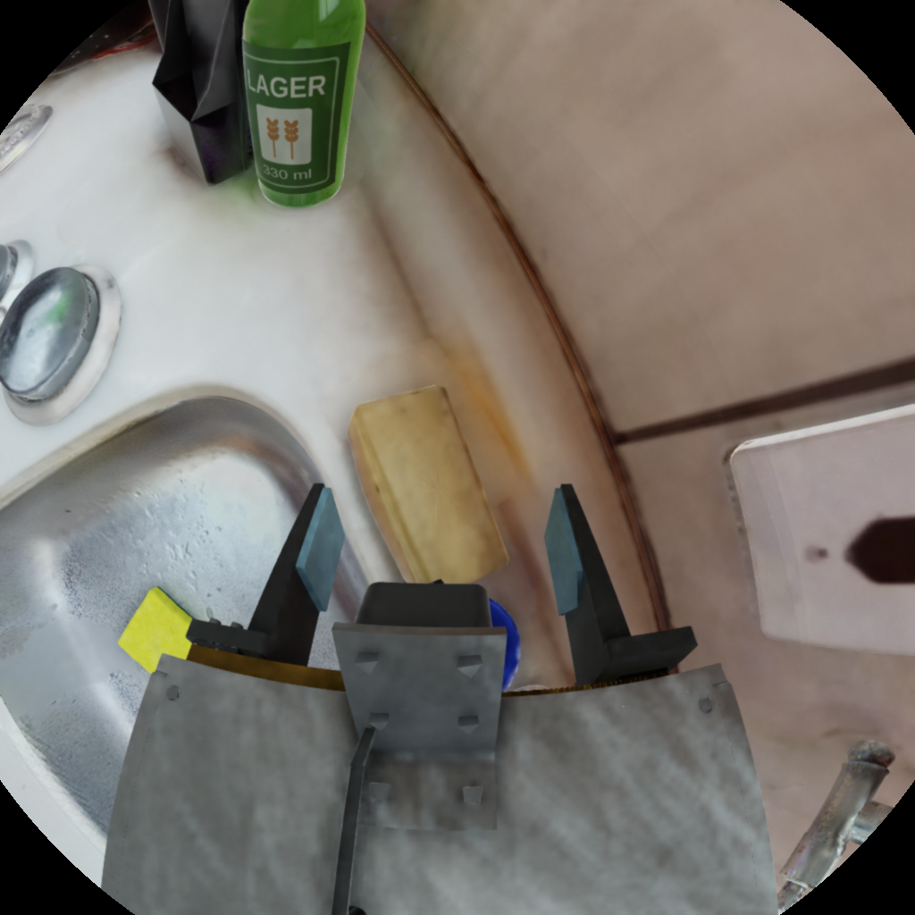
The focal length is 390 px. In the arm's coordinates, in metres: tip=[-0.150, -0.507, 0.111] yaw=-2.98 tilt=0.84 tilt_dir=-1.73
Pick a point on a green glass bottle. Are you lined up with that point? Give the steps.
Green glass bottle: pixel (294, 88)
Where the gripper would land if lowered vertically: (429, 513)
Offset right in the image ≈ -0.087 m
Offset up in the image ≈ 0.184 m
Image right, in the arm's axes = (cos(yaw), sin(yaw)) = (cos(-2.98), sin(-2.98)) = (-0.987, -0.161)
Image up, in the arm's axes = (-sin(yaw), cos(yaw)) = (0.161, -0.987)
Move = offset right × image right + offset up × image up = -0.087 × (-0.987, -0.161) + 0.184 × (0.161, -0.987) = (0.115, -0.168) m
Goal = tip + move = (-0.150, -0.507) + (0.115, -0.168) = (-0.035, -0.675) m
Distance to move = √(0.115² + (-0.168)²) = 0.204 m
Lined up (within 0.02 m)? 0.204 ≥ 0.02, so no
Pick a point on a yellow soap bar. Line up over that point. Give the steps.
Yellow soap bar: pixel (422, 503)
Where the gripper would land if lowered vertically: (429, 513)
Offset right in the image ≈ -0.003 m
Offset up in the image ≈ 0.005 m
Image right, in the arm's axes = (cos(yaw), sin(yaw)) = (cos(-2.98), sin(-2.98)) = (-0.987, -0.161)
Image up, in the arm's axes = (-sin(yaw), cos(yaw)) = (0.161, -0.987)
Move = offset right × image right + offset up × image up = -0.003 × (-0.987, -0.161) + 0.005 × (0.161, -0.987) = (0.004, -0.004) m
Goal = tip + move = (-0.150, -0.507) + (0.004, -0.004) = (-0.146, -0.511) m
Distance to move = √(0.004² + (-0.004)²) = 0.006 m
Already lined up (within 0.02 m)? 0.006 < 0.02, so yes
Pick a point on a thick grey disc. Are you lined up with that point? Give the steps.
Thick grey disc: pixel (57, 336)
Where the gripper would land if lowered vertically: (429, 513)
Offset right in the image ≈ -0.215 m
Offset up in the image ≈ 0.085 m
Image right, in the arm's axes = (cos(yaw), sin(yaw)) = (cos(-2.98), sin(-2.98)) = (-0.987, -0.161)
Image up, in the arm's axes = (-sin(yaw), cos(yaw)) = (0.161, -0.987)
Move = offset right × image right + offset up × image up = -0.215 × (-0.987, -0.161) + 0.085 × (0.161, -0.987) = (0.226, -0.049) m
Goal = tip + move = (-0.150, -0.507) + (0.226, -0.049) = (0.076, -0.556) m
Distance to move = √(0.226² + (-0.049)²) = 0.231 m
Lined up (within 0.02 m)? 0.231 ≥ 0.02, so no
